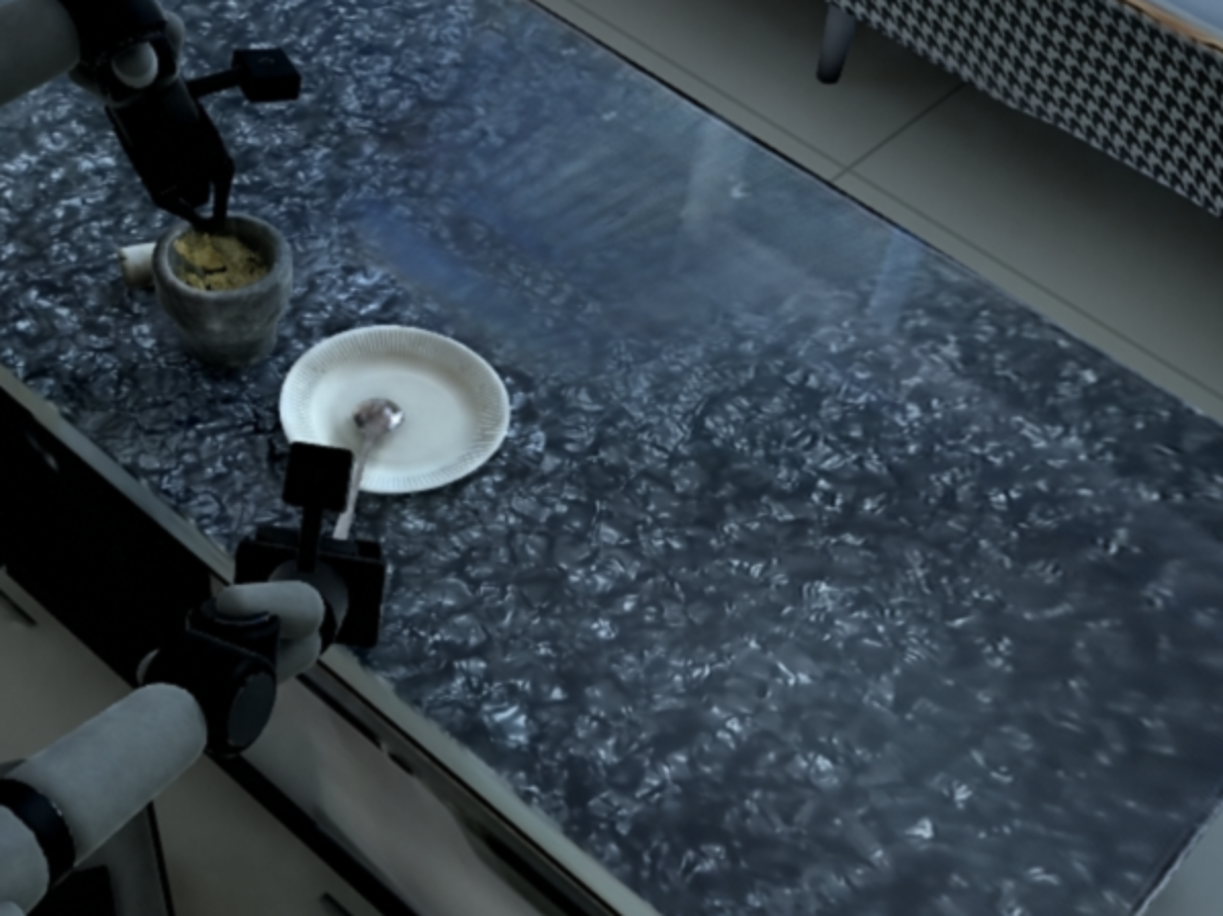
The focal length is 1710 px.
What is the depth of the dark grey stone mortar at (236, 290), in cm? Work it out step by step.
Real span ≈ 10.6 cm
Edges: (155, 290), (292, 290)
Span in pixels = 292 - 155 = 137 px
Depth = focal length × real span / span in pixels = 1710 × 10.6 / 137 = 132.3 cm
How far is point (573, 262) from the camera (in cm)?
152.8
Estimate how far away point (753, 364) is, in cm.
147.2
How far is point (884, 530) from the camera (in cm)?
137.1
